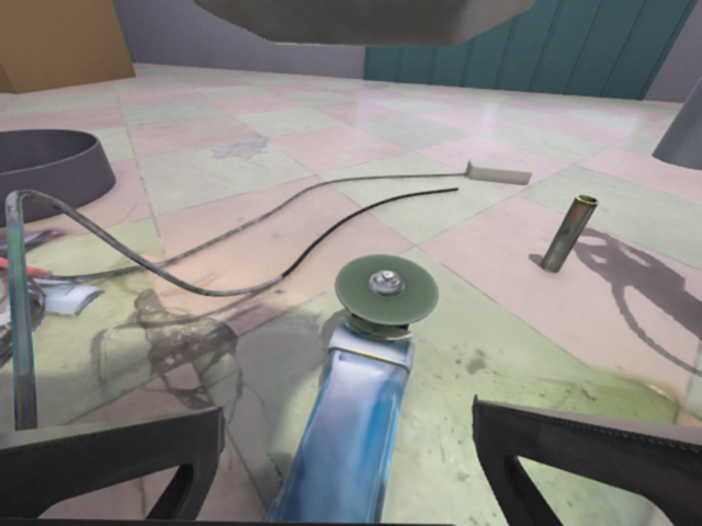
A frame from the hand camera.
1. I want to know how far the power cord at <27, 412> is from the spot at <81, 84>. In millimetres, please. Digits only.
1828
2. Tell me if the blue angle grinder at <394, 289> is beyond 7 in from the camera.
Yes.
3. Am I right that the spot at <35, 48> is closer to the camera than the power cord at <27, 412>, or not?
No.
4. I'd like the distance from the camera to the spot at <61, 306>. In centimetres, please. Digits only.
30.5
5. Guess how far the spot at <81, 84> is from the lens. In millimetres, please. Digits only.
1343
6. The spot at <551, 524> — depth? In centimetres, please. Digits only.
6.7
